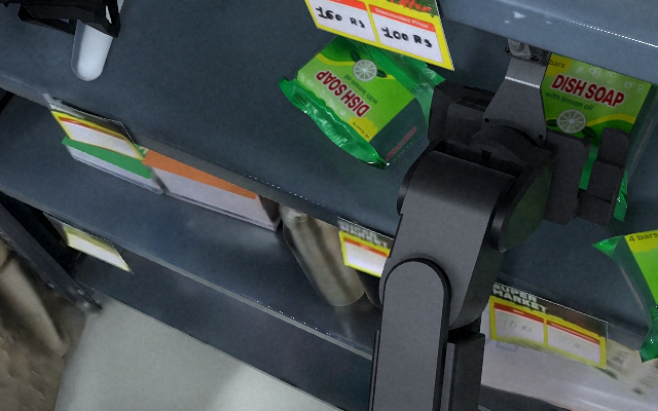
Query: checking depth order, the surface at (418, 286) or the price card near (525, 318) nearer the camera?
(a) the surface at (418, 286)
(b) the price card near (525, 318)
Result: a
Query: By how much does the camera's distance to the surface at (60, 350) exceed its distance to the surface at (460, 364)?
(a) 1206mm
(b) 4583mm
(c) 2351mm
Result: a
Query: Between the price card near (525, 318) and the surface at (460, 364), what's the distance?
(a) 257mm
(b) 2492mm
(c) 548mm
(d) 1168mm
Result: a
